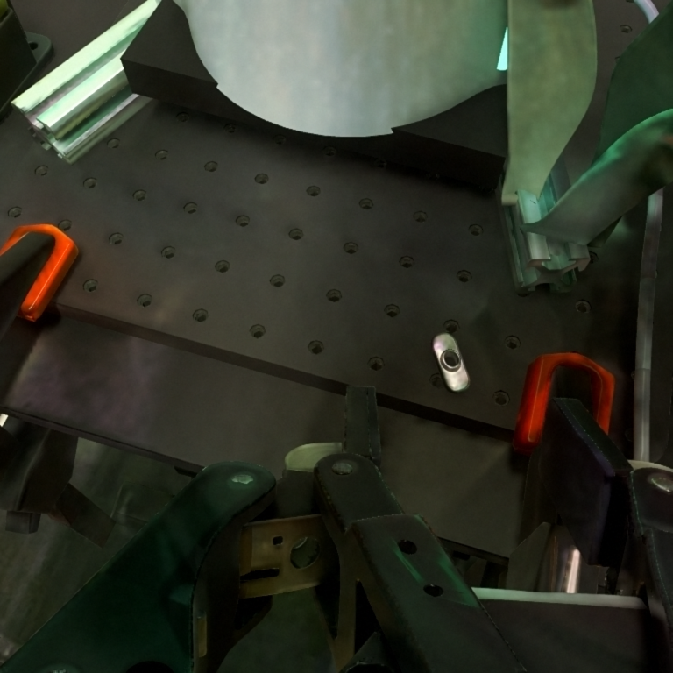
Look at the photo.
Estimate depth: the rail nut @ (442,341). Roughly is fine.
Somewhere near 0.27 m.
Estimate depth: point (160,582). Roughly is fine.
Somewhere near 0.09 m.
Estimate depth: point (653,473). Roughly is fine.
Somewhere near 0.13 m.
